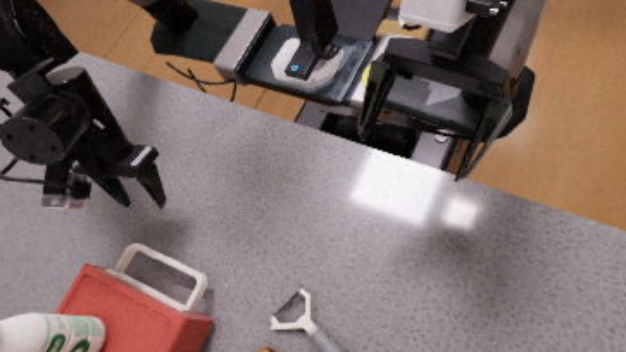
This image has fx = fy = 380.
Give me the depth of pixel 104,104. Answer in a sentence.
In this image, the depth of pixel 104,104 is roughly 19.1 in.
At what distance from the camera does pixel 38,147 appear? Answer in a sentence.
The z-distance from the camera to pixel 38,147 is 16.0 in.
Work out how far pixel 76,220 is from the camera's viewpoint. Answer in a sentence.
The range from the camera to pixel 76,220 is 27.6 in.
distance from camera to the white yogurt drink bottle at 71,339? Answer in a sentence.
The image puts the white yogurt drink bottle at 71,339 at a depth of 17.8 in.
Give an estimate of the distance between pixel 102,132 and the white yogurt drink bottle at 71,339. Answer in a sentence.
A string stretched from pixel 102,132 to the white yogurt drink bottle at 71,339 would measure 9.7 in.
Report the depth value at pixel 499,276. Answer in a sentence.
From the lens, pixel 499,276 is about 18.0 in away.
How far do you reckon pixel 535,323 is from pixel 499,276? Answer in a sentence.
The distance of pixel 535,323 from pixel 499,276 is about 2.5 in.
how far pixel 544,252 from pixel 38,147
Answer in a sentence.
The Euclidean distance from pixel 544,252 to pixel 38,147 measures 23.1 in.
